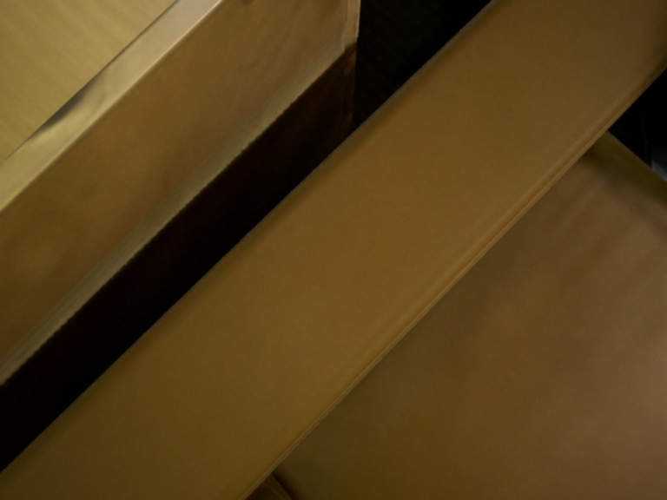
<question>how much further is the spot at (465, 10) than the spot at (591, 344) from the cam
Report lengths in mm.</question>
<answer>541 millimeters</answer>
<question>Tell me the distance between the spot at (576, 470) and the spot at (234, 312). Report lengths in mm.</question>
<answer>381 millimeters</answer>
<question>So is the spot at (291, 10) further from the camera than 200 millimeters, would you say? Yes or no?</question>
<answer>yes</answer>
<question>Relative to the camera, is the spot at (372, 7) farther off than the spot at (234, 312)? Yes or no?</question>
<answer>yes</answer>
